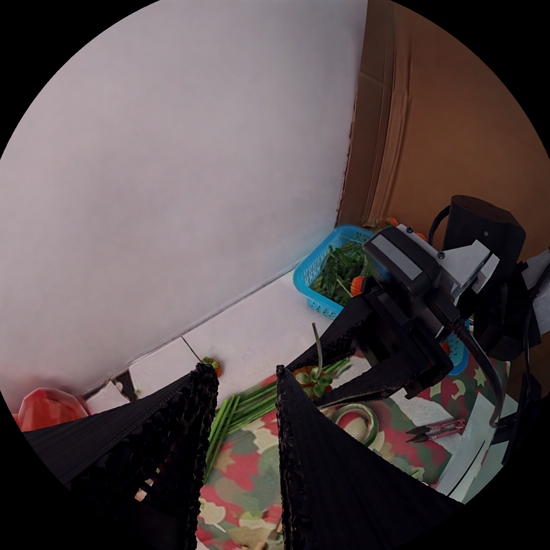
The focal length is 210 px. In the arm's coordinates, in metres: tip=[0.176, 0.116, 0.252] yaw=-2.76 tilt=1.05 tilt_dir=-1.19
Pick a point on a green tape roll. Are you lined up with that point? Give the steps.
Green tape roll: pixel (366, 410)
Spot straight below the gripper: (265, 416)
Offset right in the picture ~ 0.121 m
Offset up in the picture ~ -0.004 m
Picture right, in the arm's axes = (cos(yaw), sin(yaw)) = (cos(-2.76), sin(-2.76)) = (-0.928, -0.372)
Picture up, in the arm's axes = (-sin(yaw), cos(yaw)) = (0.372, -0.928)
Move = offset right * picture right + offset up * picture up = 0.121 * (-0.928, -0.372) + (-0.004) * (0.372, -0.928) = (-0.114, -0.041) m
New position = tip + move = (0.176, 0.116) + (-0.114, -0.041) = (0.062, 0.075) m
Distance to move = sqrt((-0.114)**2 + (-0.041)**2) = 0.121 m
Lined up (within 0.02 m)? 0.121 >= 0.02, so no
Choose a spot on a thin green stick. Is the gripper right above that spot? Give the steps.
Thin green stick: pixel (209, 469)
Spot straight below the gripper: (265, 416)
Offset right in the picture ~ -0.061 m
Offset up in the picture ~ -0.075 m
Picture right, in the arm's axes = (cos(yaw), sin(yaw)) = (cos(-2.76), sin(-2.76)) = (-0.928, -0.372)
Picture up, in the arm's axes = (-sin(yaw), cos(yaw)) = (0.372, -0.928)
Move = offset right * picture right + offset up * picture up = -0.061 * (-0.928, -0.372) + (-0.075) * (0.372, -0.928) = (0.029, 0.092) m
New position = tip + move = (0.176, 0.116) + (0.029, 0.092) = (0.205, 0.208) m
Distance to move = sqrt(0.029**2 + 0.092**2) = 0.096 m
Lined up (within 0.02 m)? 0.096 >= 0.02, so no
